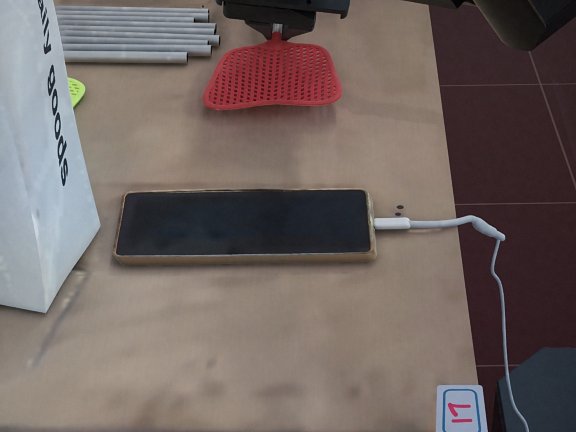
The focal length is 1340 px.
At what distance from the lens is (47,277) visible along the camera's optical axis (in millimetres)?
831

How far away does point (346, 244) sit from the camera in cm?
88.0

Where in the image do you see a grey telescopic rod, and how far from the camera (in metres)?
(147,56), 1.107 metres

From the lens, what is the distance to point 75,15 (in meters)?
1.174

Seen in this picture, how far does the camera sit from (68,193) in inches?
33.85

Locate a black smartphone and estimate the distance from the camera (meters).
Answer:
(148, 239), 0.887 meters

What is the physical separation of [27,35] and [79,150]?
11.6 cm

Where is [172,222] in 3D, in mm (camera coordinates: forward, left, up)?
(903, 78, -5)

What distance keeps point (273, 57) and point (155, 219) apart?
230mm

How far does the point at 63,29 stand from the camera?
1150mm

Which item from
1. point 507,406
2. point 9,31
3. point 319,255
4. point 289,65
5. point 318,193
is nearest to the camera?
point 9,31

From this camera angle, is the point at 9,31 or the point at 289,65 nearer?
the point at 9,31

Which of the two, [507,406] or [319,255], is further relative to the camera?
[507,406]

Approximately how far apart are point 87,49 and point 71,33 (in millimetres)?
32

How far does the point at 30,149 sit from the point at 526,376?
35.27 inches

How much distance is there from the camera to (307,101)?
3.337ft

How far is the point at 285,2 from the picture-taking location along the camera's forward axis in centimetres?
101.1

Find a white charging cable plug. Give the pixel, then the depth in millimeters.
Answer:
(377,224), 900 millimeters

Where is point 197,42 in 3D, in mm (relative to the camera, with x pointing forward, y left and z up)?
(1125, 76, 145)

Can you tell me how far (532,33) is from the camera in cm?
66.5
